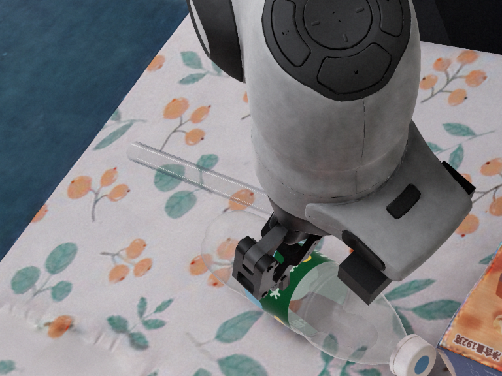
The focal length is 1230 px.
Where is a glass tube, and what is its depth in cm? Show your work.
Location: (191, 170)
Opposite edges: (197, 187), (205, 167)
Size in the image = sqrt((205 - 197)**2 + (187 - 167)**2) = 22 px
Real size ~ 1.9 cm
Distance from the camera = focal length * real size / size in the image = 1230 * 1.9 / 22 = 106.2 cm
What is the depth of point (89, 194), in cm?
119.5
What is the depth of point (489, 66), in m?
1.096
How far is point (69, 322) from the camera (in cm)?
109.4
